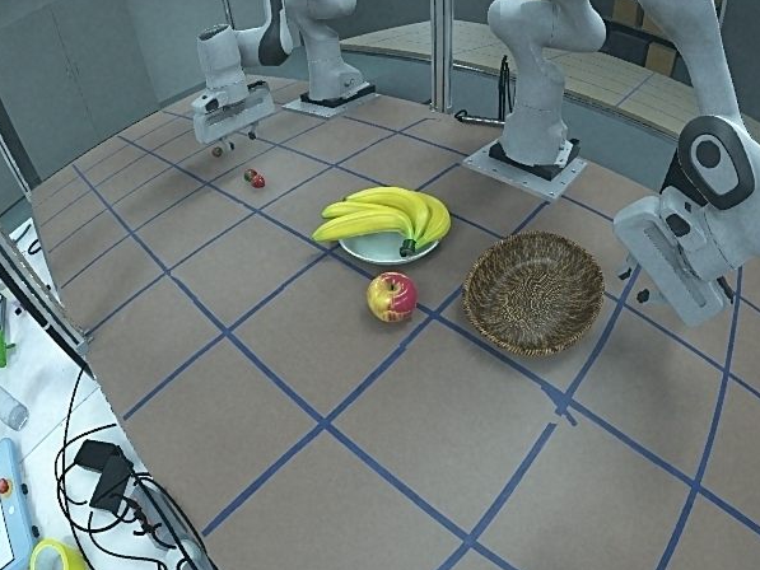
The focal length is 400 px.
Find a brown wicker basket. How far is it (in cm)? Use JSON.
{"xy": [541, 314], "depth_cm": 61.5}
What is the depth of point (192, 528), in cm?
43.9
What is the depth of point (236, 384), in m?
0.576
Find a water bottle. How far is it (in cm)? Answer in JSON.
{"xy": [9, 412], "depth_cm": 58.0}
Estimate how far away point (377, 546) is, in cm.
42.6
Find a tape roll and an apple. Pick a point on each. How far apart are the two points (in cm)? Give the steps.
Tape roll: at (43, 559), depth ≈ 43.6 cm
Apple: at (400, 295), depth ≈ 58.0 cm
Offset in the image plane ≈ 73.9 cm
Depth offset = 58.0 - 43.6 = 14.4 cm
Straight-line distance = √(offset in the image plane² + depth offset²) = √(73.9² + 14.4²) = 75.3 cm
